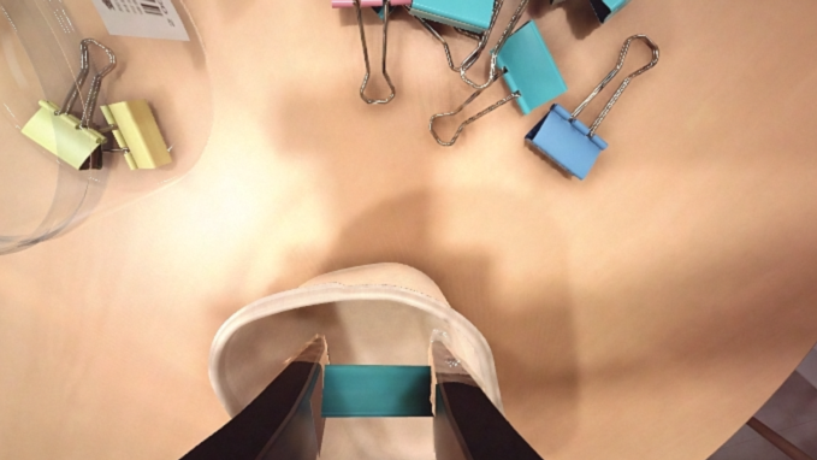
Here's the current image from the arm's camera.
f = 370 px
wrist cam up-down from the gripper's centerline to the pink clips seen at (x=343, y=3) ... Up by 3.4 inches
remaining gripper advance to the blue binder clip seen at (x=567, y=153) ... 2.7 inches
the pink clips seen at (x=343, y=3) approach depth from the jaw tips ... 2.6 inches
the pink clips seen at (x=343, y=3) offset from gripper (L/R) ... Left by 0.5 inches
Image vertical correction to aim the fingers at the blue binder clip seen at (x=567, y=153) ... Up
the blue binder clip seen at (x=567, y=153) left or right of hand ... Right
